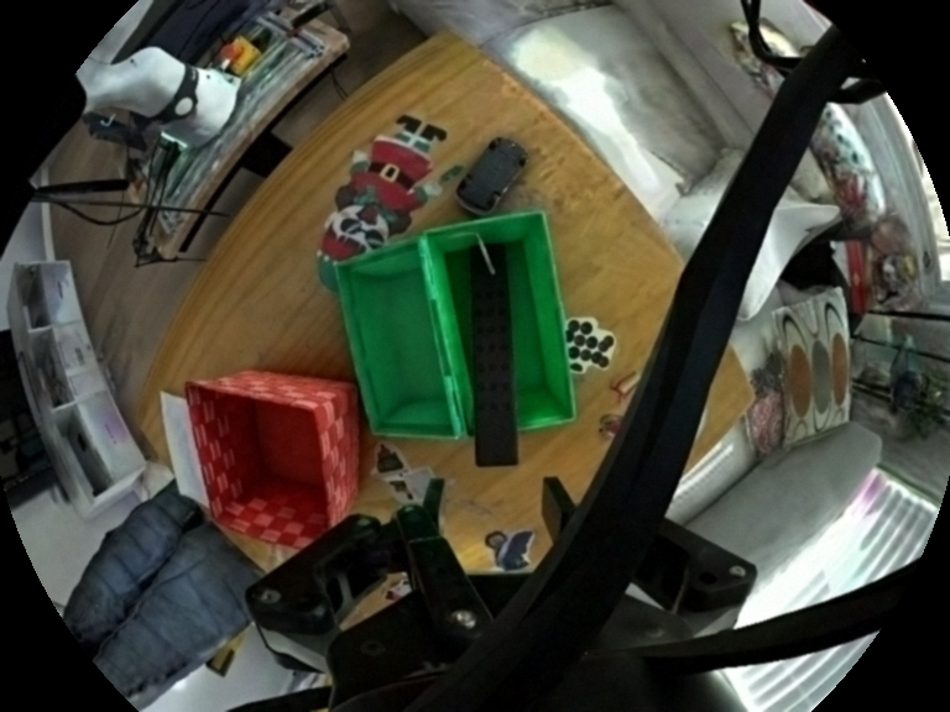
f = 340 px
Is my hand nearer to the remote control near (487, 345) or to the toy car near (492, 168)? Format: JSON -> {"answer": "remote control"}
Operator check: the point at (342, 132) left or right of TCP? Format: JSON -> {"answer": "left"}
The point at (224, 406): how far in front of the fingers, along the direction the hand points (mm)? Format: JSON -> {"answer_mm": 80}
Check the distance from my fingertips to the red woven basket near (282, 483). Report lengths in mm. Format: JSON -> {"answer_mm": 246}
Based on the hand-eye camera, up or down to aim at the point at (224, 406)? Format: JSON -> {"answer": "up"}
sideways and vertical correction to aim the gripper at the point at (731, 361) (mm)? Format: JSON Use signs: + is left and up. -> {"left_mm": -249, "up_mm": 59}
